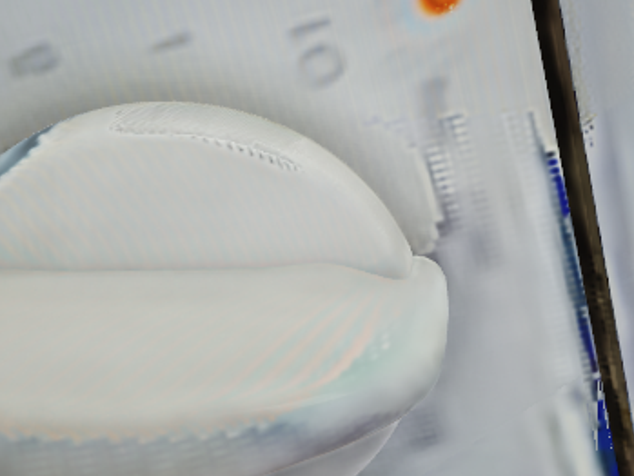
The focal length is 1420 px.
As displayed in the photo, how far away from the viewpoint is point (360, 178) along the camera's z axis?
140 mm

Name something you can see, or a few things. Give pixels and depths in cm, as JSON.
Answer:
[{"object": "stove knob", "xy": [140, 300], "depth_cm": 13.7}]

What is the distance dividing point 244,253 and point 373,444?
2.8cm

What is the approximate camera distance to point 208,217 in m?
0.136

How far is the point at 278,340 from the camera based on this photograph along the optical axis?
133mm

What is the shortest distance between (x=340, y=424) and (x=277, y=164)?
2.5 cm

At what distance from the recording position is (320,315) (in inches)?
5.35

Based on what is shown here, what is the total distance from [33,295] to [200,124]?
0.023m

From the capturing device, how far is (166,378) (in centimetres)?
13.0

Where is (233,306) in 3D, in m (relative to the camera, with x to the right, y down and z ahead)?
(-0.008, 0.006, 0.137)

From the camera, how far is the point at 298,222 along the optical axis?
13.7 centimetres

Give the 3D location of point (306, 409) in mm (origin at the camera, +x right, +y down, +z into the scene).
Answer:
(-1, 15, 128)

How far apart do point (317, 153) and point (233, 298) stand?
0.016 metres

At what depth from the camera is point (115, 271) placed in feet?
0.453

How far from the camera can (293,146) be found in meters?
0.136
